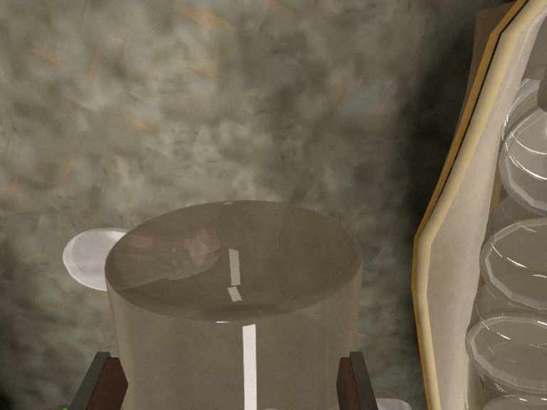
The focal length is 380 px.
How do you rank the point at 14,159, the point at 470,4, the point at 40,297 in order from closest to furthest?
the point at 470,4 < the point at 14,159 < the point at 40,297

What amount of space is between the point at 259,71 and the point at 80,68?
163 millimetres

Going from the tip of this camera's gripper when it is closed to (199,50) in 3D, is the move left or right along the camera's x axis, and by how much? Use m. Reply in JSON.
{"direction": "left", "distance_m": 0.054}

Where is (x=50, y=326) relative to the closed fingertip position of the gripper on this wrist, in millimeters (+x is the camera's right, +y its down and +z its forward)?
(-264, 100, 358)

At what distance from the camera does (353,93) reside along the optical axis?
37.1cm

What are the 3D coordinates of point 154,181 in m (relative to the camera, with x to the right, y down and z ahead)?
(-0.124, -0.024, 0.401)

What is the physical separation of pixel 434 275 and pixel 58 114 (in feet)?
1.18

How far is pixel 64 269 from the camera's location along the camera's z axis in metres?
0.44

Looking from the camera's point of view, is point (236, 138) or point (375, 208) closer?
point (236, 138)

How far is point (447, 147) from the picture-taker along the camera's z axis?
15.74 inches

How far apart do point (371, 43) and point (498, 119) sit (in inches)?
6.64

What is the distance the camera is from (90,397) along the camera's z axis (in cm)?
10.4

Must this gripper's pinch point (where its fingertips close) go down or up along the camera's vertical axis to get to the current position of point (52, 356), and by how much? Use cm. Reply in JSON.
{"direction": "down", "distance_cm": 14.6}

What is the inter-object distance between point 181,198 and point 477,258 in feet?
1.04

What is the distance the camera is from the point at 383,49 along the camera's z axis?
355 mm

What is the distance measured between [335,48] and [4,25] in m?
0.29

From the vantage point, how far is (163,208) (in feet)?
1.36

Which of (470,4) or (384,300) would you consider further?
(384,300)

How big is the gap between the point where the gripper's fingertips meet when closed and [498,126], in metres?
0.21

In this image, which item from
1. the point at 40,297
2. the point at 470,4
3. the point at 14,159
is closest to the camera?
the point at 470,4

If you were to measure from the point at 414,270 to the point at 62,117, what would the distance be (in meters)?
0.34

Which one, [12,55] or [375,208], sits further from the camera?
[375,208]

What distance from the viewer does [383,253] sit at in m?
0.45

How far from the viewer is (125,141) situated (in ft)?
1.25

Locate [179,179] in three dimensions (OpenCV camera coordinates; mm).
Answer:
(-98, -26, 401)

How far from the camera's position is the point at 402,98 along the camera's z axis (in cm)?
37.5

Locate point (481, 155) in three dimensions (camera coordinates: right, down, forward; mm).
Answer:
(128, -30, 236)
